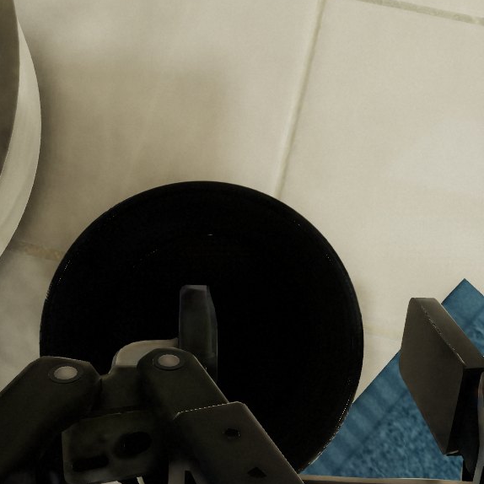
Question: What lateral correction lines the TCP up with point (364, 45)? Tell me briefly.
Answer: The off-center distance of point (364, 45) from the gripper centerline is 2.8 cm to the right.

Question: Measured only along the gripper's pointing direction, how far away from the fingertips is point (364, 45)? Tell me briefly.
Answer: For the fingertips to be even with point (364, 45), the arm must advance 7.9 cm.

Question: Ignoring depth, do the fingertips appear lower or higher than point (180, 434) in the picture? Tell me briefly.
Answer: The fingertips are higher in the picture.

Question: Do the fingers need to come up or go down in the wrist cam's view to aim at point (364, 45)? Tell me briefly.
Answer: To face point (364, 45) head-on, the arm should shift in its camera frame up.

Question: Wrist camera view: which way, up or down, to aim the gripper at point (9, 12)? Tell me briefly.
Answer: In the camera picture, the vertical way to aim at point (9, 12) is up.

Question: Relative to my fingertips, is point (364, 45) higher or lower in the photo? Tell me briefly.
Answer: In the photo, point (364, 45) appears higher than the fingertips.

